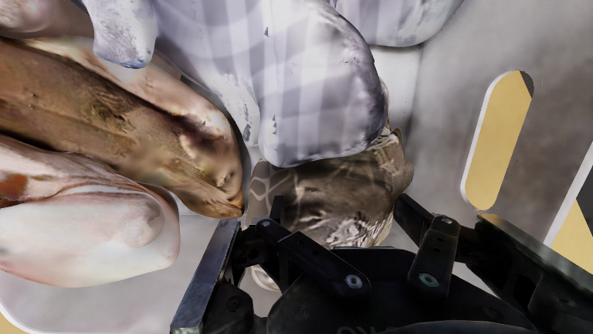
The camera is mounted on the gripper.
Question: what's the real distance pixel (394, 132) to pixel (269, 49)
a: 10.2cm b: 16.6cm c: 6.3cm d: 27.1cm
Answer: a

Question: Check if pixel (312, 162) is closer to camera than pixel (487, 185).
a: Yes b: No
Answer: a

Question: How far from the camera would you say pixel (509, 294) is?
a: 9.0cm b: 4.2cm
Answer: a

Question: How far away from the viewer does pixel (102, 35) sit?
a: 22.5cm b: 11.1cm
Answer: b

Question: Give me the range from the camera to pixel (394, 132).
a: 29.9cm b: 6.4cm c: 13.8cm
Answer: c

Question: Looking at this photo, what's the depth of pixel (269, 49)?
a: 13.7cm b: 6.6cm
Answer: a

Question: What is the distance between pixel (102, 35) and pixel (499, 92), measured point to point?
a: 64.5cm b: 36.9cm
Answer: b

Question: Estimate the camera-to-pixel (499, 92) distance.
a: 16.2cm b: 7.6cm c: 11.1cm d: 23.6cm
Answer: d

